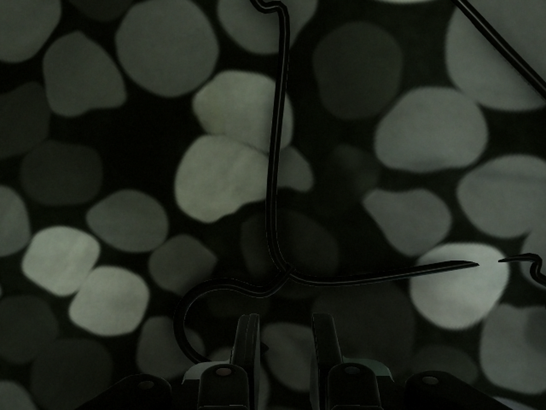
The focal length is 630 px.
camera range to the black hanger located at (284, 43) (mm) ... 306
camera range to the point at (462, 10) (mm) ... 304
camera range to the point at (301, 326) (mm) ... 353
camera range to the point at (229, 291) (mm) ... 350
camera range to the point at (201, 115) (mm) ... 326
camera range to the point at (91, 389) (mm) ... 337
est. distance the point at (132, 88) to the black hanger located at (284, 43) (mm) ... 85
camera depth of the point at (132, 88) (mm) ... 332
